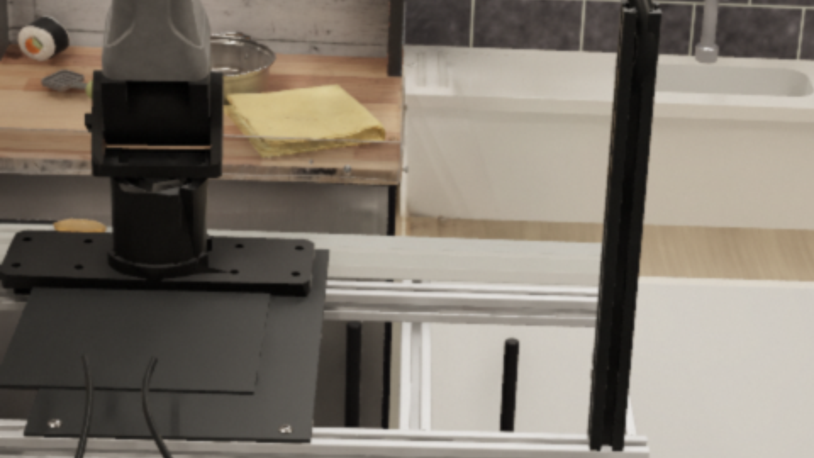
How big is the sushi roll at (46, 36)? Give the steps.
Physical span ≈ 3.9 cm
Opposite edges: (22, 50), (63, 27)
Apparent span = sqrt((63 - 22)^2 + (50 - 27)^2) = 47 px
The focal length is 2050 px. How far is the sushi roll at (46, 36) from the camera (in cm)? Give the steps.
Distance from the camera = focal length * physical span / apparent span = 2050 * 3.9 / 47 = 170.1 cm
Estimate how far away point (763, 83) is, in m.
1.785
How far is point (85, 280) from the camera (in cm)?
131.6
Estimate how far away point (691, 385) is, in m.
1.684
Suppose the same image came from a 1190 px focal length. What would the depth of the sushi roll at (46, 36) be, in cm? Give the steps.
Distance from the camera = focal length * physical span / apparent span = 1190 * 3.9 / 47 = 98.7 cm
